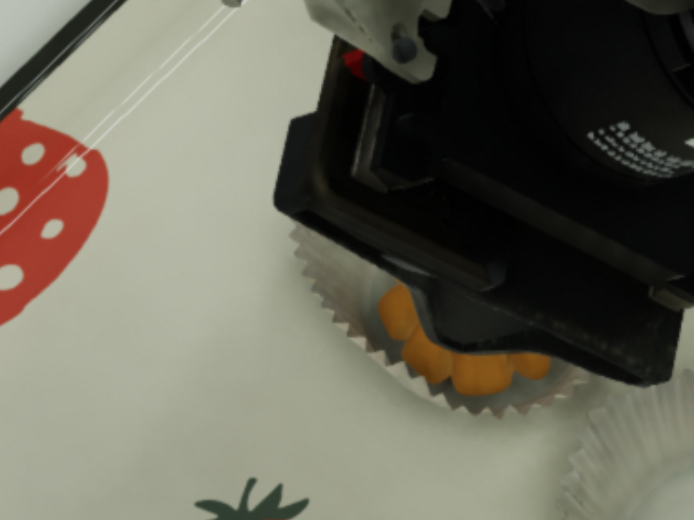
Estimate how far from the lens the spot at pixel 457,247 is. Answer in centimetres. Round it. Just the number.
95
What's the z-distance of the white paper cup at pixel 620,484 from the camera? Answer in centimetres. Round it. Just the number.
107
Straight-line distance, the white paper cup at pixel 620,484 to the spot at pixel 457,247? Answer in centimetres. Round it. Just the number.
14
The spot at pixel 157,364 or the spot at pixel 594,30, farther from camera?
spot at pixel 157,364
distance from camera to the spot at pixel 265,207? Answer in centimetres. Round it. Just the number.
110
